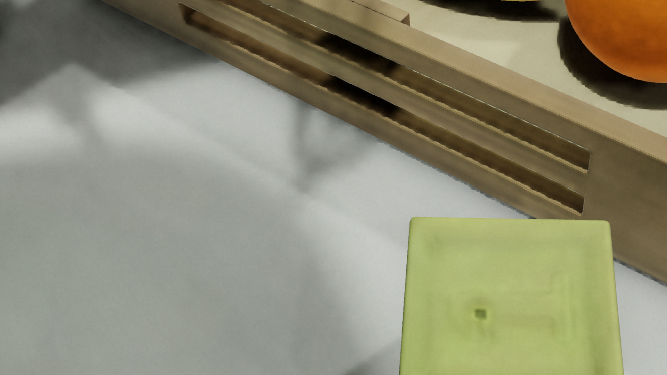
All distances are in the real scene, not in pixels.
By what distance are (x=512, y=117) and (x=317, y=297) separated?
8.3cm

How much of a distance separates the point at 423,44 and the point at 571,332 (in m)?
0.110

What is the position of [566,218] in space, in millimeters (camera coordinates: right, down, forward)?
(74, 10, 320)

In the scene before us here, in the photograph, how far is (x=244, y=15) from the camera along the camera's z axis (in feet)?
1.193

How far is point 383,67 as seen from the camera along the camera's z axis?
0.338 meters

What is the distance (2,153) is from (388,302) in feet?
0.520

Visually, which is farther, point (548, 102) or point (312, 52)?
point (312, 52)

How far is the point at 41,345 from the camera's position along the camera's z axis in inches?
12.65

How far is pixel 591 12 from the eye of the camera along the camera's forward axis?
1.090ft

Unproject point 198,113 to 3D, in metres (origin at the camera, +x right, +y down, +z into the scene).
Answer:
(-0.050, -0.028, 0.381)

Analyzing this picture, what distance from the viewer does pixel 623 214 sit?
0.300 m

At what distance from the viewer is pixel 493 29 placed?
38.7 centimetres

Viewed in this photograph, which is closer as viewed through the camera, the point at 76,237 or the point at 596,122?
the point at 596,122

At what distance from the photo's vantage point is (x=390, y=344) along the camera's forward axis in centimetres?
30.8

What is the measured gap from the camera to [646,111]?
13.86 inches

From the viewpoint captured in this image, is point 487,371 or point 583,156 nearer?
point 487,371

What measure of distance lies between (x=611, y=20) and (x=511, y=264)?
0.108 meters
